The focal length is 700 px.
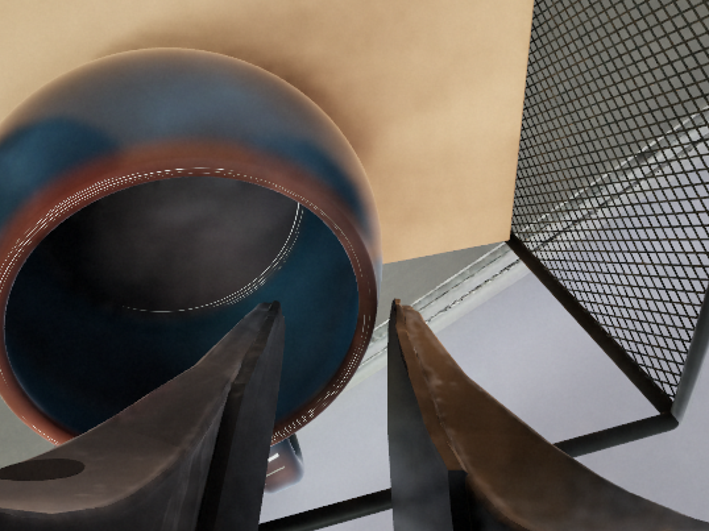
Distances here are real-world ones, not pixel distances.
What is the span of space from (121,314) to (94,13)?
0.253 ft

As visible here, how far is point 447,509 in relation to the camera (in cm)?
7.1

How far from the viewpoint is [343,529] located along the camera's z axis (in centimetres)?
47.8

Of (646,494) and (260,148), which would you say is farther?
(646,494)

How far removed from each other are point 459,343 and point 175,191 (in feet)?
1.26

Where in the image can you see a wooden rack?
(397, 73)

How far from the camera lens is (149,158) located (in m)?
0.11

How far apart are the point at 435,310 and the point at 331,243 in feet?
1.01

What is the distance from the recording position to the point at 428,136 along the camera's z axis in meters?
0.19

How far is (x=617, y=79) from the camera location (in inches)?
16.05

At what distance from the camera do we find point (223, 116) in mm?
122

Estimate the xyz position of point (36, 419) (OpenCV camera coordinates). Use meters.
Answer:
(-0.060, 0.029, 0.132)

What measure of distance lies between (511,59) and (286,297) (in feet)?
0.29

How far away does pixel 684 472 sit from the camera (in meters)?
0.39

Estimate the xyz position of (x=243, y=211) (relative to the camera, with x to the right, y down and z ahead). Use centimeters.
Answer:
(-2.9, -1.4, 18.3)

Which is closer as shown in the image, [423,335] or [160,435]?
[160,435]

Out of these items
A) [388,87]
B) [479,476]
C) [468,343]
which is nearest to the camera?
[479,476]

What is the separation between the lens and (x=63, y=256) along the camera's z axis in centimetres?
17.5
